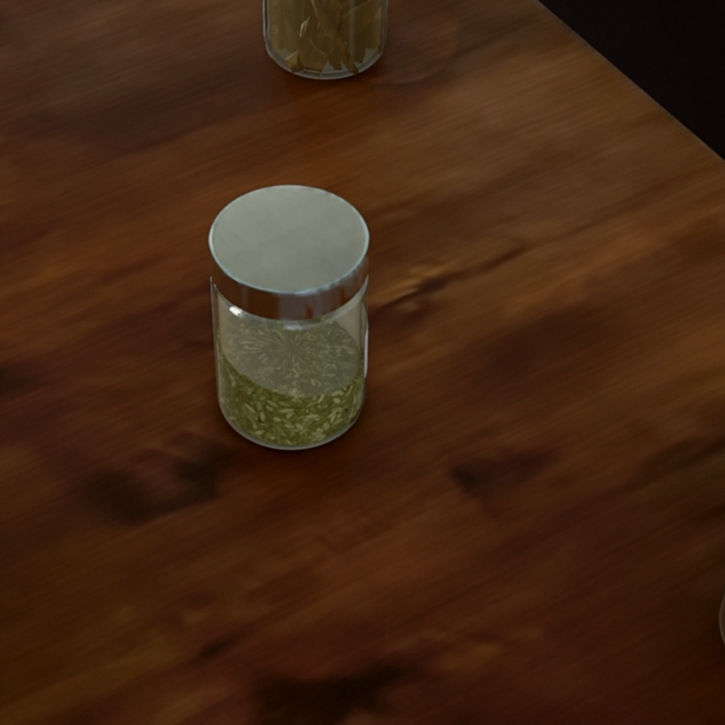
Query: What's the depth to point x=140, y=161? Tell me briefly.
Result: Point x=140, y=161 appears at a camera distance of 118 centimeters.
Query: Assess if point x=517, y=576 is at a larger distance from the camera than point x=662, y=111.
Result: No.
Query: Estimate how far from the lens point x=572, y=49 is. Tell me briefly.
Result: The range from the camera to point x=572, y=49 is 126 centimeters.
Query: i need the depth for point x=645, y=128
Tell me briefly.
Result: Point x=645, y=128 is at a depth of 121 centimeters.
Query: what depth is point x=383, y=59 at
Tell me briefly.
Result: The camera sees point x=383, y=59 at a depth of 125 centimeters.
